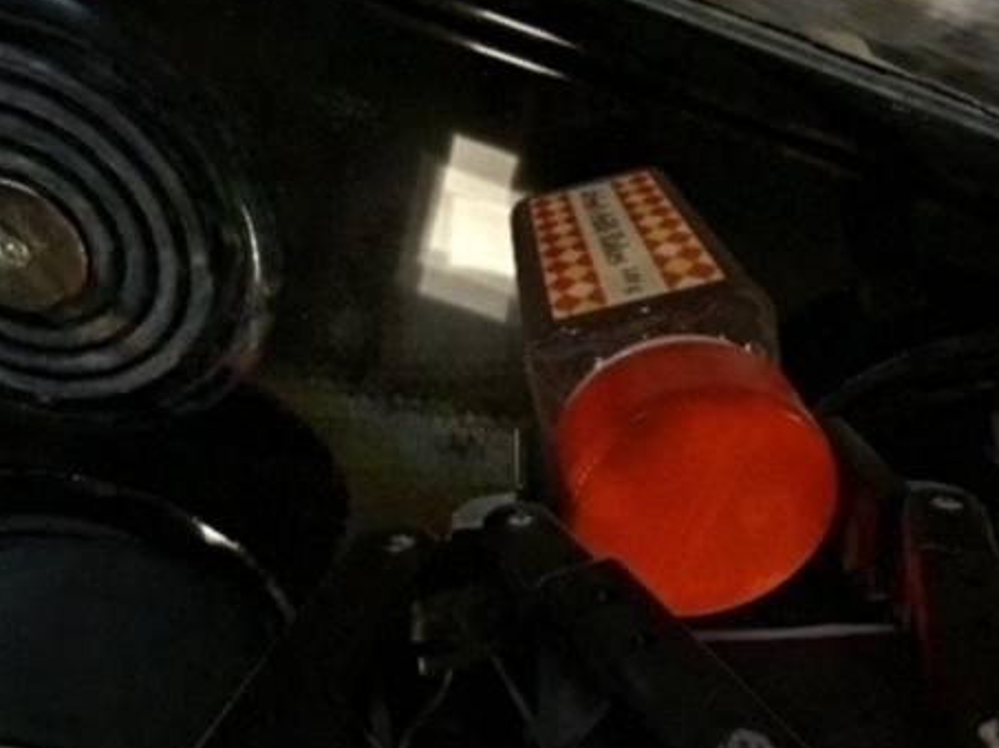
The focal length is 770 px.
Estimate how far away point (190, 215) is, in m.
0.288
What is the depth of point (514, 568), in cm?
11.0
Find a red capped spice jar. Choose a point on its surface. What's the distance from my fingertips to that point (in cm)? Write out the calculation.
Where the fingertips would meet: pixel (674, 457), depth: about 17.3 cm
Red capped spice jar: pixel (647, 287), depth: about 17.6 cm
Forward = object depth - fingertip depth = 17.6 - 17.3 = 0.3 cm
Right of the fingertips: about -0.6 cm
Down from the fingertips: about -3.9 cm
Total distance = sqrt(forward^2 + right^2 + down^2) = sqrt(0.3^2 + (-0.6)^2 + (-3.9)^2) = 4.0 cm
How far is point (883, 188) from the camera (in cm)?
30.6
